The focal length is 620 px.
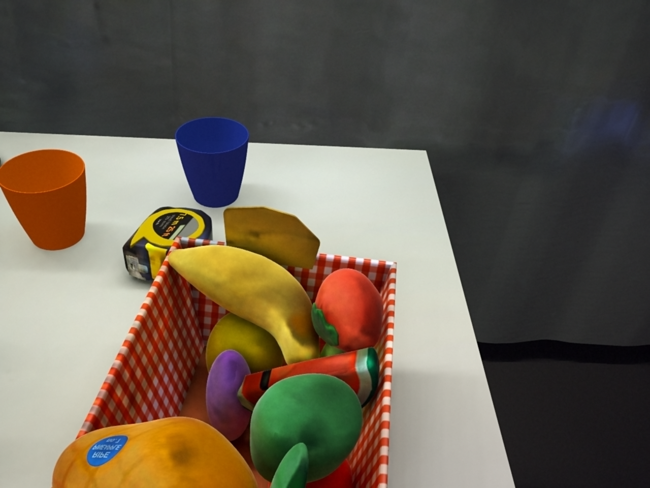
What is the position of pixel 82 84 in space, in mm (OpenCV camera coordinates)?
(-416, -273, 1061)

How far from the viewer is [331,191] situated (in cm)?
72.9

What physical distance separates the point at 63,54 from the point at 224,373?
81.5 cm

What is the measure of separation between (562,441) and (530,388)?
14.9 centimetres

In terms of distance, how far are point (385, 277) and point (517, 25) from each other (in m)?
0.717

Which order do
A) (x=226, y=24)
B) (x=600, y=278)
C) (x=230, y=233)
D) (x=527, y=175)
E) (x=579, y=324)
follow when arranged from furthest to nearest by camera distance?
(x=579, y=324) > (x=600, y=278) > (x=527, y=175) > (x=226, y=24) > (x=230, y=233)

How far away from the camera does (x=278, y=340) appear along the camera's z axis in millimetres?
445

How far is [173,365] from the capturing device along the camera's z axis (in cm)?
46.9

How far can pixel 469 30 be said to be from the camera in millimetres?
1015

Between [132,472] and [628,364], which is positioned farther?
[628,364]

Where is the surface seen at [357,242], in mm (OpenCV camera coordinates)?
(35, -2, 658)

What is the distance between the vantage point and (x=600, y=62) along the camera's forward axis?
41.42 inches

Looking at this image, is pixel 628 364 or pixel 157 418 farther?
pixel 628 364

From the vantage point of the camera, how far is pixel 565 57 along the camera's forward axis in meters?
1.052

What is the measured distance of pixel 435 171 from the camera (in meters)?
1.187

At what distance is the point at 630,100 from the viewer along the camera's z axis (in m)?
1.110

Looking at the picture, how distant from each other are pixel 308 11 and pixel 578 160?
58.0 centimetres

